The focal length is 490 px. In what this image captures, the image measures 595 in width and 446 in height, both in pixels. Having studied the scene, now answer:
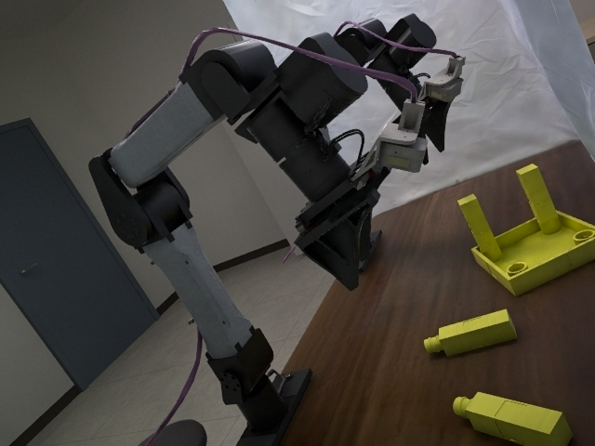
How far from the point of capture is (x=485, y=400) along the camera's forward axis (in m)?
0.547

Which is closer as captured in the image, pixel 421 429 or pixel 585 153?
pixel 421 429

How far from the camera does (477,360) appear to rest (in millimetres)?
661

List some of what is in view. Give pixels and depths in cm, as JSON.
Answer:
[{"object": "yellow square tabletop", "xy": [548, 247], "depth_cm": 82.1}, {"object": "yellow table leg", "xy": [469, 333], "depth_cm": 68.0}]

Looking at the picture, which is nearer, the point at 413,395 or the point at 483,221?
the point at 413,395

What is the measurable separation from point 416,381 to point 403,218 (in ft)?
2.318

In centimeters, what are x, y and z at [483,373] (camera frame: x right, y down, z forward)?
(24.3, 19.7, 63.2)

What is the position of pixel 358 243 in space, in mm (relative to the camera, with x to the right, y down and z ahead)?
(62, 21, 496)

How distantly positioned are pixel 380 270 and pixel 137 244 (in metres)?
0.611

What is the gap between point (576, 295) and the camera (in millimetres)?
680

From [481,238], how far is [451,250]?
0.515ft

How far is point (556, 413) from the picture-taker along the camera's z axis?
48.5cm

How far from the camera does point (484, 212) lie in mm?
1102

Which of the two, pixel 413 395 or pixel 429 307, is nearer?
pixel 413 395

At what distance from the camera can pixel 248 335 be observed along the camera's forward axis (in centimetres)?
70.9

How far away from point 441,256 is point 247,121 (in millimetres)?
624

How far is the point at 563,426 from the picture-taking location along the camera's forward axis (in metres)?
0.482

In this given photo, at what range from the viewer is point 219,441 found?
2195 millimetres
